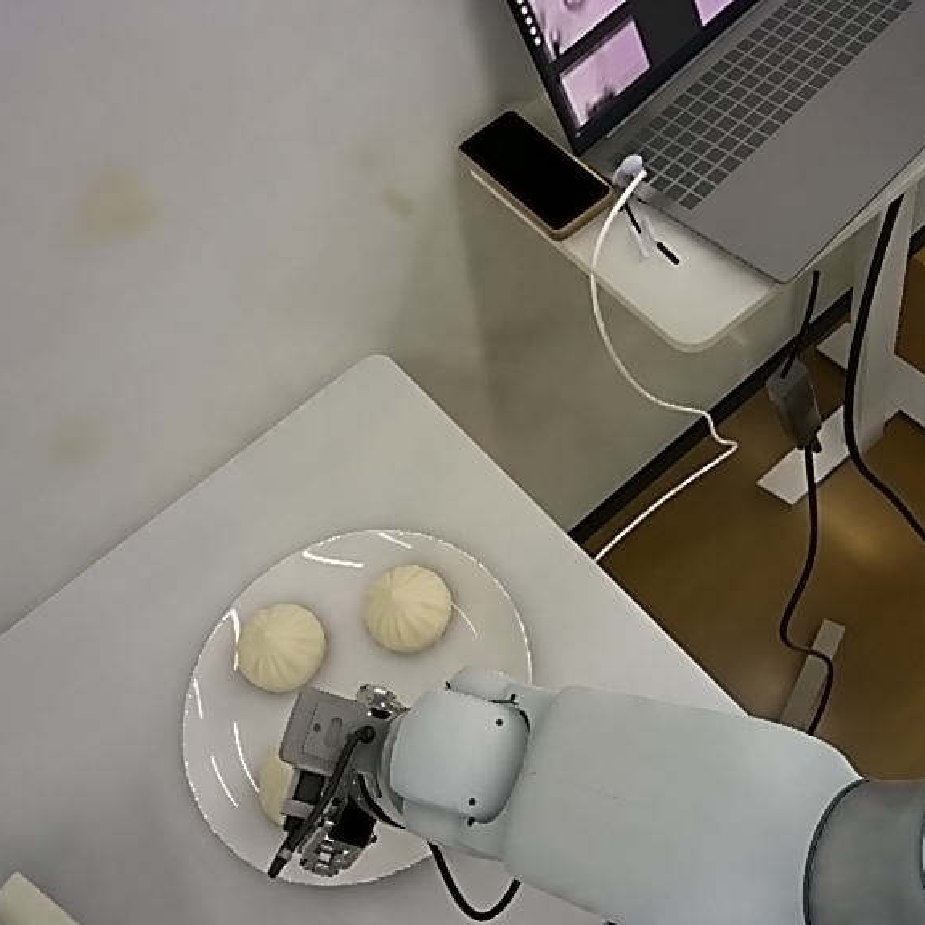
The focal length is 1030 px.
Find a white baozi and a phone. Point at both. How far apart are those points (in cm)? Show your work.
White baozi: pixel (400, 606), depth ~ 90.0 cm
Phone: pixel (532, 185), depth ~ 96.7 cm
Difference in the image plane ~ 40.3 cm
Depth difference = 96.7 - 90.0 = 6.7 cm
Distance = sqrt(difference in the image plane**2 + depth difference**2) = sqrt(40.3**2 + 6.7**2) = 40.9 cm
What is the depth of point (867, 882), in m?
0.34
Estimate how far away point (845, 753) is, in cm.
155.6
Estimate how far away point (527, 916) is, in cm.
81.8
